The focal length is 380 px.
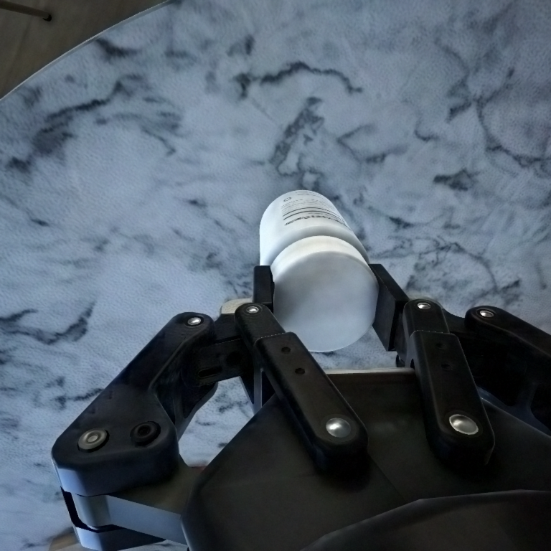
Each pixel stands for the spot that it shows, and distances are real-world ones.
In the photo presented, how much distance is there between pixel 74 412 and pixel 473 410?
1.163 ft

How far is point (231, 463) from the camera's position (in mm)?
75

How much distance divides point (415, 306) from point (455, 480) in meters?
0.064

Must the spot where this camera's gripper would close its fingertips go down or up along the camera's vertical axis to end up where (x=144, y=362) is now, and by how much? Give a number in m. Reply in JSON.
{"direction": "down", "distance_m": 0.019}

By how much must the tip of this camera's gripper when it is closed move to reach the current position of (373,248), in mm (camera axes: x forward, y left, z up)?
(121, -57, 24)

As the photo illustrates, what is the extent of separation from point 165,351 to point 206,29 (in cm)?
20.9

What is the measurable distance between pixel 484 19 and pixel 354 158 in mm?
111

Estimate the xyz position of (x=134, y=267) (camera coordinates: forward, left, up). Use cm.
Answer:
(28.9, 10.6, 0.6)

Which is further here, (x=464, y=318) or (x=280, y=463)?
(x=464, y=318)

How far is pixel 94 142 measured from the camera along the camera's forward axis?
0.251 metres

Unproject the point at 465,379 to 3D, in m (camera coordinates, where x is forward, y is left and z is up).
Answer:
(0.088, -0.044, -0.024)

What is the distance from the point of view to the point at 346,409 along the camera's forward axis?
7.9cm

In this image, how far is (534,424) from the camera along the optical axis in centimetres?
11.0

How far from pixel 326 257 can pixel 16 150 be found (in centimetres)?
22.7

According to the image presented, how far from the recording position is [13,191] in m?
0.261

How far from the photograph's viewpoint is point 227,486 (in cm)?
7.0

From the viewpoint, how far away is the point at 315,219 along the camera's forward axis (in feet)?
0.570

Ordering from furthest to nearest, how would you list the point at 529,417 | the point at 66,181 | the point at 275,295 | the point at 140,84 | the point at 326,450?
1. the point at 66,181
2. the point at 140,84
3. the point at 275,295
4. the point at 529,417
5. the point at 326,450

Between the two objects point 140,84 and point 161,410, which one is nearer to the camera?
point 161,410

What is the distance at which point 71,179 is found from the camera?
0.260m

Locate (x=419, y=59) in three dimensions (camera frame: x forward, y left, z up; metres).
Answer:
(0.243, -0.091, 0.136)

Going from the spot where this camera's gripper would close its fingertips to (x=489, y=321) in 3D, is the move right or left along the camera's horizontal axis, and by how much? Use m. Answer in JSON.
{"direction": "right", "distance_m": 0.049}

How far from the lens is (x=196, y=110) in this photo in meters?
0.247

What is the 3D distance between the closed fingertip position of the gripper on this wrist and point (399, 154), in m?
0.144

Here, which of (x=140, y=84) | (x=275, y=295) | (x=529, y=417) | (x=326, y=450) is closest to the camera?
(x=326, y=450)

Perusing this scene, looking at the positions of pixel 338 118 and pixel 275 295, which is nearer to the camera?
pixel 275 295

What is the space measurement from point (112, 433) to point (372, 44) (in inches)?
10.04
